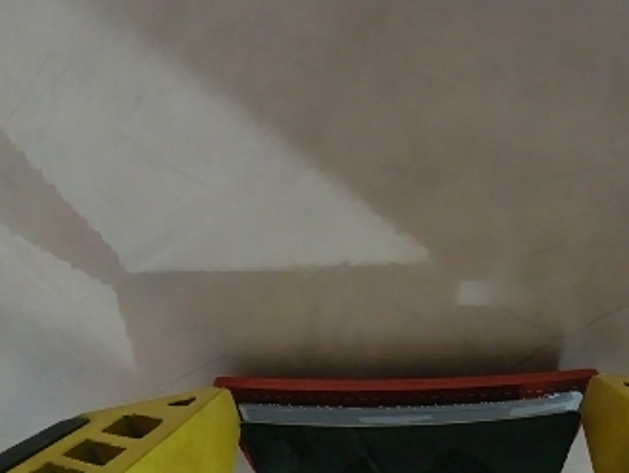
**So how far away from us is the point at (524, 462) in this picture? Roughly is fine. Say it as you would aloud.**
Nine centimetres

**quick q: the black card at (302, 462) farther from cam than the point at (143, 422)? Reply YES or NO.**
YES

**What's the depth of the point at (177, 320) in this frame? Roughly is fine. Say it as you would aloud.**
Eleven centimetres

